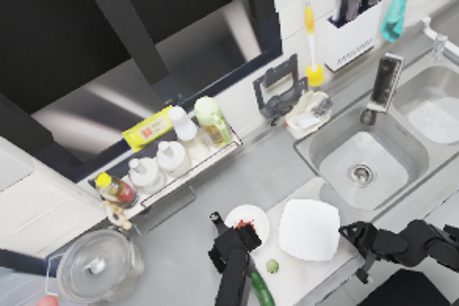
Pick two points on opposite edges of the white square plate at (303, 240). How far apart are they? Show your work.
Real size ≈ 18.3 cm
Opposite edges: (309, 199), (309, 260)
Size in pixels = 260 - 199 = 61 px
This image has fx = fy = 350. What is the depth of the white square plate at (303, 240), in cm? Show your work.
Distance from the camera = focal length · real size / size in pixels = 350 · 18.3 / 61 = 105.0 cm
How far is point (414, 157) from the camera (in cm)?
132.3
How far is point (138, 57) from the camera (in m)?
0.778
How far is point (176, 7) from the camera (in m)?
1.092
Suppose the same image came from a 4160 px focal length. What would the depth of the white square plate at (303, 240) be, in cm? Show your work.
Distance from the camera = focal length · real size / size in pixels = 4160 · 18.3 / 61 = 1248.0 cm
